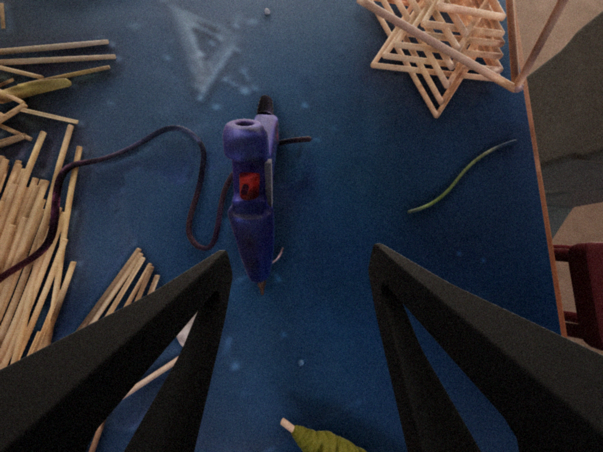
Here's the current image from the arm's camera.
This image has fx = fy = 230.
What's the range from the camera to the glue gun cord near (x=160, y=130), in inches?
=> ~8.0 in.
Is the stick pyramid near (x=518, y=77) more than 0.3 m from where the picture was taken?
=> No.
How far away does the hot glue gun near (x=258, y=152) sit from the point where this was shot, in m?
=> ~0.112 m.
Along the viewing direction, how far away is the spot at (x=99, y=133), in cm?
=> ~20.5 cm.
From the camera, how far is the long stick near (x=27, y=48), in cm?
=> ~20.7 cm.
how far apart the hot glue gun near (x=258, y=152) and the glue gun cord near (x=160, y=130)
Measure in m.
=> ~0.146 m.
